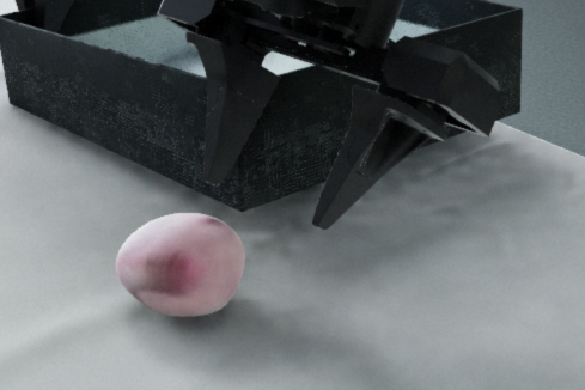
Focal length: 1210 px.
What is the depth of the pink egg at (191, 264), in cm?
62.9
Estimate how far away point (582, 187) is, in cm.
81.1
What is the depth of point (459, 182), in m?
0.806
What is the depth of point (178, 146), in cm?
72.3
